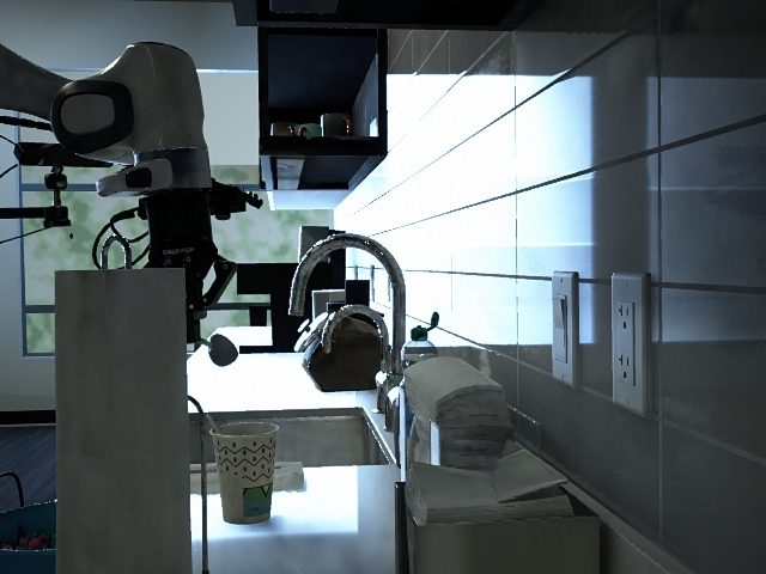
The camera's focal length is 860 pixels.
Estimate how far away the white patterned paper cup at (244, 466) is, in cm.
114.7
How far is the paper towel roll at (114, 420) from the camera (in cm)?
67.8
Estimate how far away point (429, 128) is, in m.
1.65
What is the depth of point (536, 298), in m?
0.97
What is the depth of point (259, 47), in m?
2.20
